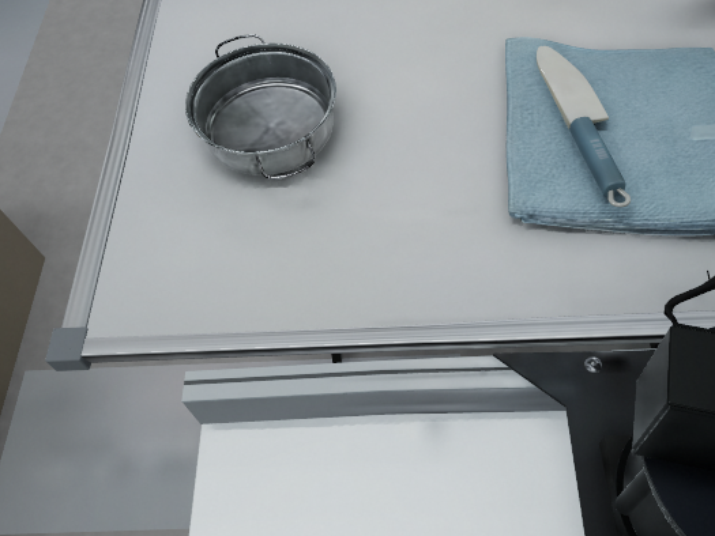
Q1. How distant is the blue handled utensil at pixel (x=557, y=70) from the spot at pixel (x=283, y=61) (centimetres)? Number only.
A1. 18.6

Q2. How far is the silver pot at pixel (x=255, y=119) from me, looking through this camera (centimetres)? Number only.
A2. 47.7

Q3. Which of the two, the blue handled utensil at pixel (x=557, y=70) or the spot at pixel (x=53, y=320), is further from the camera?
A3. spot at pixel (x=53, y=320)

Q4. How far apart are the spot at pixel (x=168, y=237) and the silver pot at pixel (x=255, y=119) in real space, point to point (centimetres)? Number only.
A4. 10.5

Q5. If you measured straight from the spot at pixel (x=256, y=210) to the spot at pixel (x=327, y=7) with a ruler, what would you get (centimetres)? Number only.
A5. 19.6

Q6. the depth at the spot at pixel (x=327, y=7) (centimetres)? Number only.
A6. 53.6

